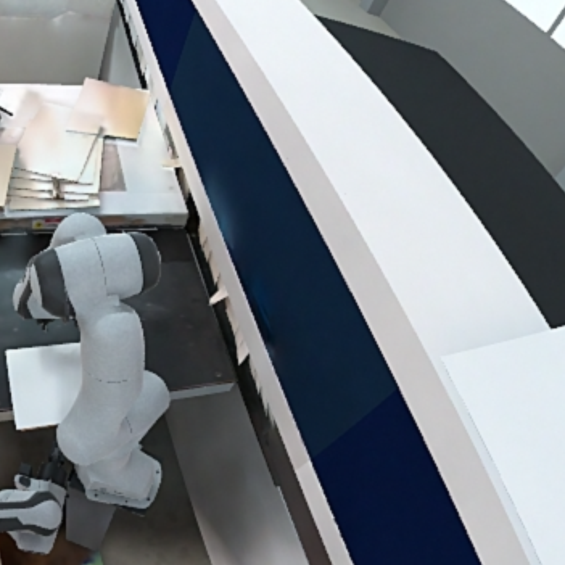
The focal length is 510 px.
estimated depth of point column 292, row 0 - 1782 mm
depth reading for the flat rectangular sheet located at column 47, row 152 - 1615 mm
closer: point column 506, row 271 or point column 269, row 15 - point column 506, row 271
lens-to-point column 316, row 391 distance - 1148 mm
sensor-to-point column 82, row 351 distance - 769 mm
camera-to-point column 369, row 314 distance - 970 mm
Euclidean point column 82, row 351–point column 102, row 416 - 143 mm
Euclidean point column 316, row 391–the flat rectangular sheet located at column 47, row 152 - 1233 mm
